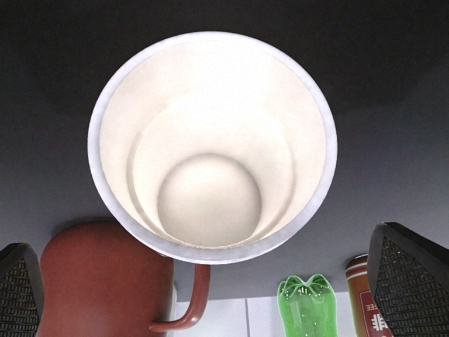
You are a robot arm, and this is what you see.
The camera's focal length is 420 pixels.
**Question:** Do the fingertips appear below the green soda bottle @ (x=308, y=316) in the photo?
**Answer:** Nope.

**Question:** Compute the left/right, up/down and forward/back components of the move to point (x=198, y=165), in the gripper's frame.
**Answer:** The hand-frame displacement from the fingertips to point (x=198, y=165) is 0.4 centimeters to the left, 1.0 centimeters down and 9.2 centimeters forward.

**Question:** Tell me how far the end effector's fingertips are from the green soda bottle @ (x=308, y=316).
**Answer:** The green soda bottle @ (x=308, y=316) lies roughly 34.4 centimeters from the fingertips.

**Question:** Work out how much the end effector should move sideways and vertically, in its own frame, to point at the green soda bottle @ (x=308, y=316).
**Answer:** The sideways and vertical offset from the gripper's axis to the green soda bottle @ (x=308, y=316) is 10.3 centimeters to the right and 23.7 centimeters down.

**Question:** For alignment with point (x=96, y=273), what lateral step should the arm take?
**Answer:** The side-to-side move that centers the gripper on point (x=96, y=273) is 6.7 centimeters to the left.

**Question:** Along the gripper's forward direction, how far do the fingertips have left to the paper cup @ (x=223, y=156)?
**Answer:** The along-axis distance from the fingertips to the paper cup @ (x=223, y=156) works out to 9.5 centimeters.

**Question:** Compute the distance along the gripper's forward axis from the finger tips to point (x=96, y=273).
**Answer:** The gripper's remaining advance to be level with point (x=96, y=273) is 11.4 centimeters.

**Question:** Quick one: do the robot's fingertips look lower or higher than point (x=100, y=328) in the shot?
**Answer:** The robot's fingertips are higher in the shot.

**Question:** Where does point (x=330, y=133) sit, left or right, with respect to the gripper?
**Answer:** To grasp point (x=330, y=133), the jaws have to slide right.

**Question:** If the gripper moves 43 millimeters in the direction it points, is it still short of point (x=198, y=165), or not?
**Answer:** yep

